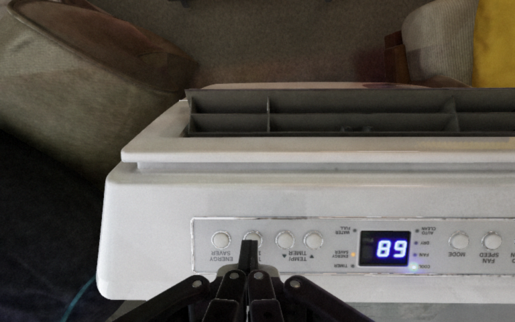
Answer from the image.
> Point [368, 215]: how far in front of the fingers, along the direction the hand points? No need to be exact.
The gripper's remaining advance to be level with point [368, 215] is 2cm.
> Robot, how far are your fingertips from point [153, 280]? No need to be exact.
Point [153, 280] is located 9cm from the end effector's fingertips.
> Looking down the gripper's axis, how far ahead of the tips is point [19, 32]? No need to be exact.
Along the gripper's pointing direction, point [19, 32] lies ahead of the fingertips by 13cm.
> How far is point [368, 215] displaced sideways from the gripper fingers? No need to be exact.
Relative to the jaws, the side-to-side position of point [368, 215] is 9cm to the right.
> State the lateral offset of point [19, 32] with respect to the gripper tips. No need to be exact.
The side-to-side move that centers the gripper on point [19, 32] is 27cm to the left.
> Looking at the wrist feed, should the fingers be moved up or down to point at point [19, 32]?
Pointing the TCP at point [19, 32] means moving it in the image up.
